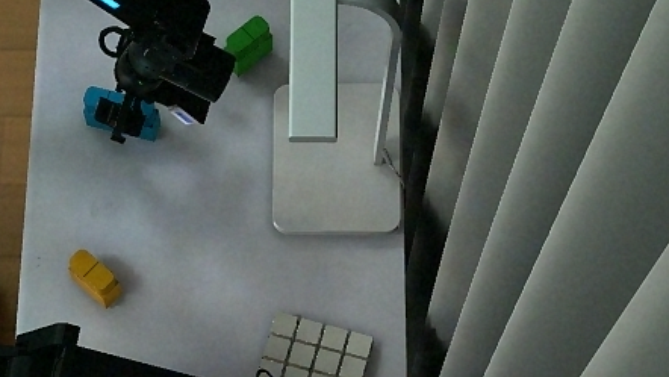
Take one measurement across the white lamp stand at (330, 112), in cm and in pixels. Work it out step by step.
Real size ≈ 16.3 cm
Edge pixels: (273, 112), (399, 112)
Size in the image = 399 - 273 = 126 px
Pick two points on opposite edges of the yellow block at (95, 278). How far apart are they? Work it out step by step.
Real size ≈ 8.0 cm
Edge pixels: (71, 258), (117, 298)
Size in the image = sqrt((117 - 71)^2 + (298 - 258)^2) = 61 px
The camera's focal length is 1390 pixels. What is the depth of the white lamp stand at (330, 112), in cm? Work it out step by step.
Distance = focal length * real size / size in the image = 1390 * 16.3 / 126 = 179.8 cm
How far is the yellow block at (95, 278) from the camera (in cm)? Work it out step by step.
Distance = focal length * real size / size in the image = 1390 * 8.0 / 61 = 182.3 cm
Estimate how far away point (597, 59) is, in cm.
91.1
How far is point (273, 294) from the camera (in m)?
1.75
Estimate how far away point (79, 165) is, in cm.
180.8
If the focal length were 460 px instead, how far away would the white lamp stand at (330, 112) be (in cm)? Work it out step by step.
Distance = focal length * real size / size in the image = 460 * 16.3 / 126 = 59.5 cm
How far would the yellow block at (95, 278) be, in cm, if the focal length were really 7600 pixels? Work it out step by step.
Distance = focal length * real size / size in the image = 7600 * 8.0 / 61 = 996.7 cm
